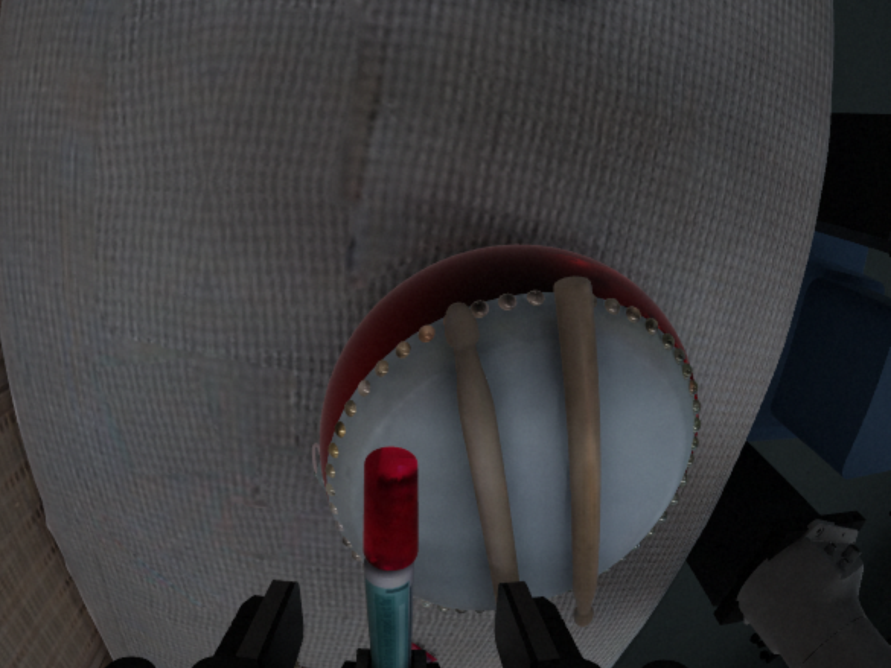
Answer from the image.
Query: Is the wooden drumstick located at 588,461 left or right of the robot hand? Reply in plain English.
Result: Right, as far as I can tell.
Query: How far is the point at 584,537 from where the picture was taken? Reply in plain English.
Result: Close to 8.8 in.
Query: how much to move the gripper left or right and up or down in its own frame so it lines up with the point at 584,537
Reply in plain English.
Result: You'd move 3.8 in right and 1.4 in down.
